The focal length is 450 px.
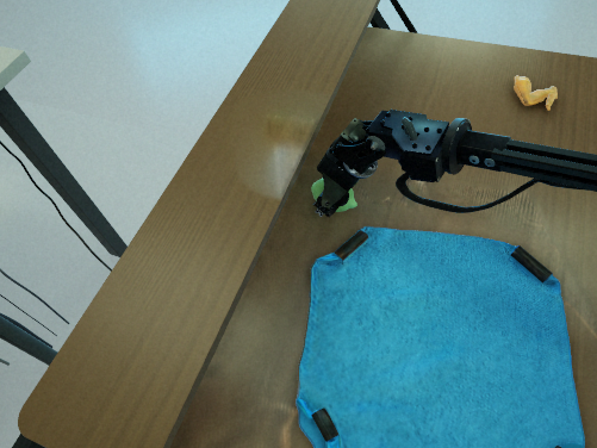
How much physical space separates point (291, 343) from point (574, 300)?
0.330 meters

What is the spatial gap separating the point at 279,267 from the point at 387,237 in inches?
5.74

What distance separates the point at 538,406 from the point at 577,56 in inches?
23.28

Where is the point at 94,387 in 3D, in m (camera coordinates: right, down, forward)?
(-0.174, 0.140, 0.384)

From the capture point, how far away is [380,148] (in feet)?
1.435

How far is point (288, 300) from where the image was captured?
55.0 centimetres

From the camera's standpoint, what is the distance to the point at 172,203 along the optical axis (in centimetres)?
49.0

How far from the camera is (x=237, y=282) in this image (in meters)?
0.428

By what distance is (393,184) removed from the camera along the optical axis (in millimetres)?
636

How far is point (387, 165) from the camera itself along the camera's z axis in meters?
0.656

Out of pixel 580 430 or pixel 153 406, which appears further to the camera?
pixel 580 430

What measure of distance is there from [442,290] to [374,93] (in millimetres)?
362

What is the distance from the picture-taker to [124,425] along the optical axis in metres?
0.364

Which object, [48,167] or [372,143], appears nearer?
[372,143]

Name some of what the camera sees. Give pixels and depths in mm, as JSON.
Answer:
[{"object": "chicken wing", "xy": [523, 93], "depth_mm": 693}]

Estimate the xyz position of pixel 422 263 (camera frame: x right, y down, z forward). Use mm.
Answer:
(154, 50, 560)

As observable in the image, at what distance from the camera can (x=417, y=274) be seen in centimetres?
55.3

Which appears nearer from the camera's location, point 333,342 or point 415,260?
point 333,342
